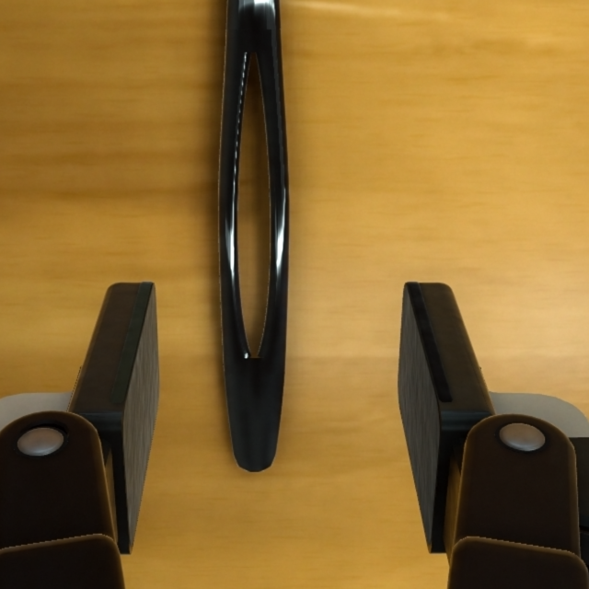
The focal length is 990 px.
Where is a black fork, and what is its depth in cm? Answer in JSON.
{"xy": [254, 371], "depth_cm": 20.4}
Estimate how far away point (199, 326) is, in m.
0.207
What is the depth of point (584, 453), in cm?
11.4
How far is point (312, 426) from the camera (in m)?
0.214
